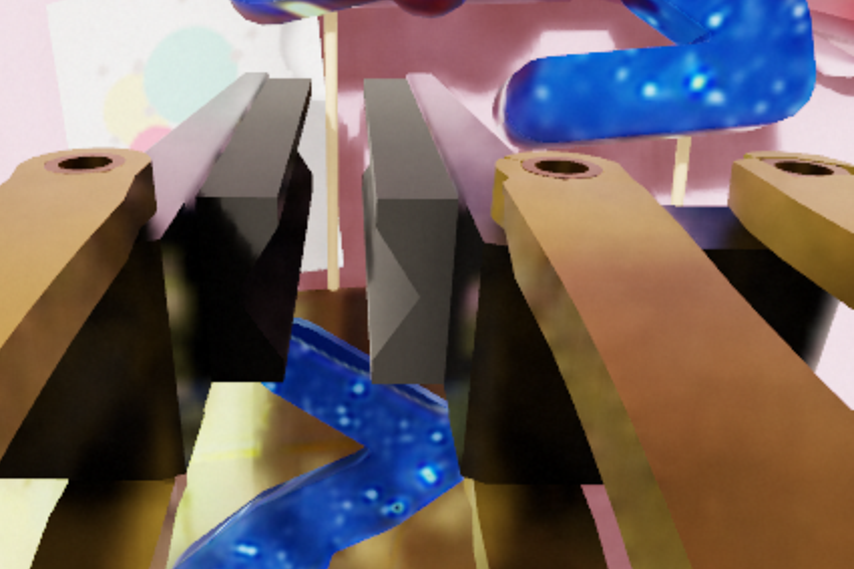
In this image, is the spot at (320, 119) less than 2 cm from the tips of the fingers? yes
